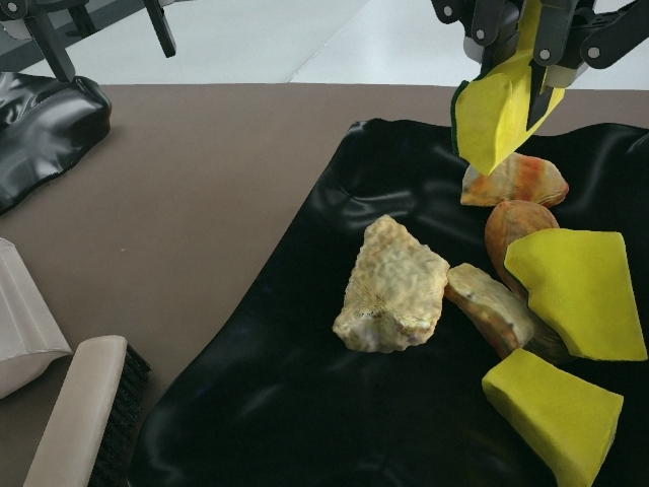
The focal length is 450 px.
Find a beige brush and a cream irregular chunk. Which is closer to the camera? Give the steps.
Beige brush: at (77, 434), depth ≈ 27.6 cm
Cream irregular chunk: at (387, 316), depth ≈ 24.1 cm
Compare the depths: 24.1 < 27.6
Closer to the camera: cream irregular chunk
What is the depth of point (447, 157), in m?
0.375
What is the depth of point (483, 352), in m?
0.269
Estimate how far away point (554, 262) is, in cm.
25.3
